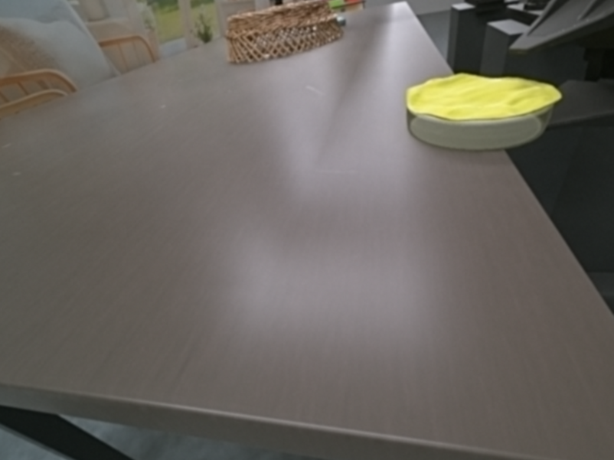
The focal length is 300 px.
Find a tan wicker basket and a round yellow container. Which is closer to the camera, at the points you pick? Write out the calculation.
Tan wicker basket: at (291, 14), depth ≈ 57.9 cm
Round yellow container: at (432, 119), depth ≈ 18.9 cm
Compare the depths: 18.9 < 57.9
Answer: round yellow container
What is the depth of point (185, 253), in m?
0.147
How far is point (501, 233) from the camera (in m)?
0.126
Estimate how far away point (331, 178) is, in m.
0.184
